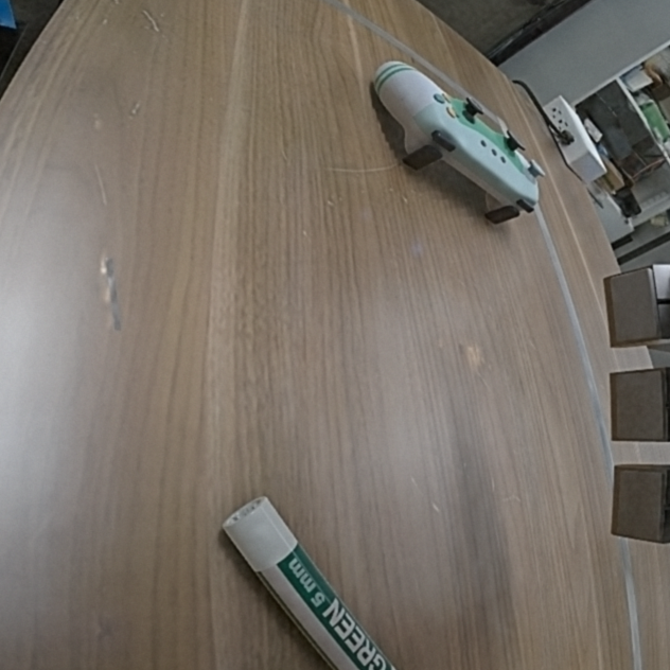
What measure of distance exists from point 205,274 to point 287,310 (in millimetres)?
40

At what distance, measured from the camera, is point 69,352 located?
0.15 m

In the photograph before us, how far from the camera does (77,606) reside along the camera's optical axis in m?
0.12

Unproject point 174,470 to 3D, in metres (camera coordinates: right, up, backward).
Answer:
(-0.054, -0.044, -0.158)

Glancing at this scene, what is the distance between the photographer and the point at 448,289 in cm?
31.1

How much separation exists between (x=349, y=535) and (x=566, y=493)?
20.0 centimetres

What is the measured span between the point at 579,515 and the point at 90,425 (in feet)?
1.05

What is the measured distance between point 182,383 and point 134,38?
0.19m

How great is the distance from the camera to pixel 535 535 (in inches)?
10.67

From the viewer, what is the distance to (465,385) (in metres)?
0.28

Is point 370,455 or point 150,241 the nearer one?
point 150,241

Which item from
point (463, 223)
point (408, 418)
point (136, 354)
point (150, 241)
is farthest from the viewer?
point (463, 223)

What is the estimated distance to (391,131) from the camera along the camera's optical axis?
1.162ft

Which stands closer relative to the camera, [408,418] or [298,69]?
[408,418]

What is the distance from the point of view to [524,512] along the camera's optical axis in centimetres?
27.2

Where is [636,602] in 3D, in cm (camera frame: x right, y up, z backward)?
(25.9, -22.4, -33.4)

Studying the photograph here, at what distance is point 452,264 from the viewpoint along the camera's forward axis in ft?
1.07
